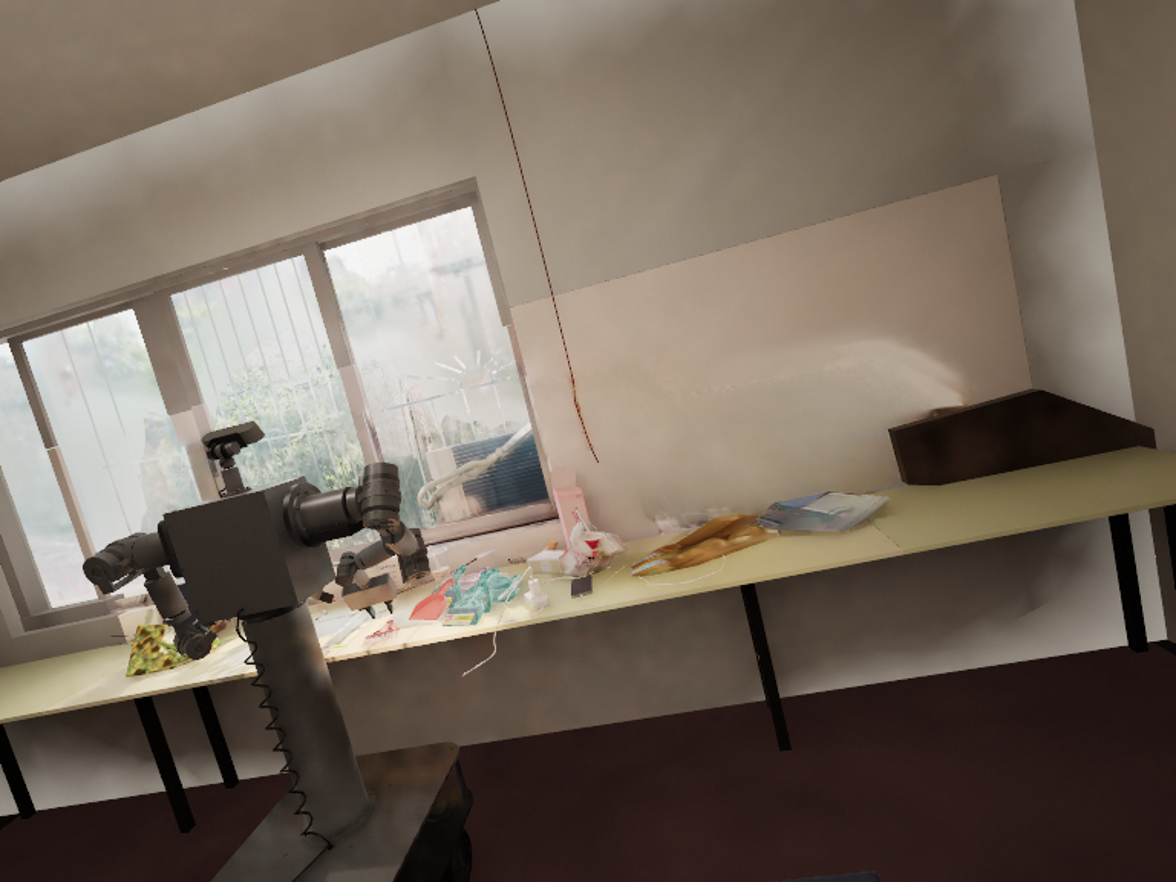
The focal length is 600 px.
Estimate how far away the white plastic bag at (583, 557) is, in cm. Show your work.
Real size ~ 17.7 cm
Edge pixels: (572, 575), (599, 532)
Size in pixels = sqrt((599 - 572)**2 + (575 - 532)**2) = 51 px
Depth = focal length * real size / size in pixels = 600 * 17.7 / 51 = 208.2 cm
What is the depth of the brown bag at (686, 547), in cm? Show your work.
Real size ~ 46.9 cm
Edge pixels: (631, 568), (759, 522)
Size in pixels = sqrt((759 - 631)**2 + (568 - 522)**2) = 136 px
Depth = focal length * real size / size in pixels = 600 * 46.9 / 136 = 206.9 cm
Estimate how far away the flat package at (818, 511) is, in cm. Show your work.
Real size ~ 34.9 cm
Edge pixels: (764, 511), (875, 511)
Size in pixels = 875 - 764 = 111 px
Depth = focal length * real size / size in pixels = 600 * 34.9 / 111 = 188.6 cm
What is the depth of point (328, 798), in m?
1.563
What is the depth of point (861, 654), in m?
2.340
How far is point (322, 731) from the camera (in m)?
1.562
